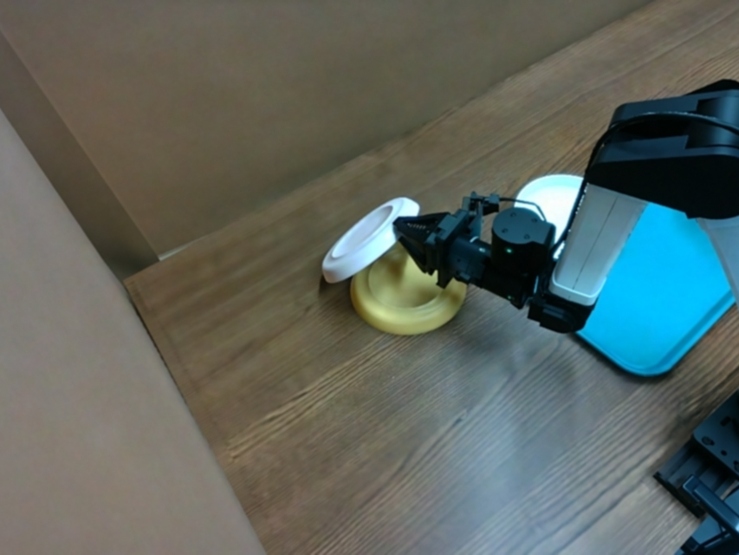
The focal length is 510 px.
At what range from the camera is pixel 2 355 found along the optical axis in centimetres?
25.3

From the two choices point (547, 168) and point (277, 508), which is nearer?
point (277, 508)

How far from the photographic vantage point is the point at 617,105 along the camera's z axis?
3.433ft

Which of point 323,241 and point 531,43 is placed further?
point 531,43

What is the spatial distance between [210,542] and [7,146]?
0.47 m

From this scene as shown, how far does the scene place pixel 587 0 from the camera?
3.787 ft

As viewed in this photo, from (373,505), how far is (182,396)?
32.0 cm

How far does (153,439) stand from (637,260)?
71.5 centimetres

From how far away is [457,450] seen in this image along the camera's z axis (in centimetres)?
64.5

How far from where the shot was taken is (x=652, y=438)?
62.3 centimetres

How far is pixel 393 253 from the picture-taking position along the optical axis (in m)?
0.83

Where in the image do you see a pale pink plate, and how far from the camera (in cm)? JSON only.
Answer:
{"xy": [342, 262], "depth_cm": 73.8}

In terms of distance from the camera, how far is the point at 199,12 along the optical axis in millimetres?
746

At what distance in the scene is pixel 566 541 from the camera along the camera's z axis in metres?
0.57

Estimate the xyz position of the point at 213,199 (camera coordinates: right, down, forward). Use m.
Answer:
(-0.287, -0.143, 0.969)

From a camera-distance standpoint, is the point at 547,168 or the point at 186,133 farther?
the point at 547,168

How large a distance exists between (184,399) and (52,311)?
41.7 centimetres

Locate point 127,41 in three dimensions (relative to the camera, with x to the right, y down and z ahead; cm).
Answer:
(-33.2, -32.5, 72.9)
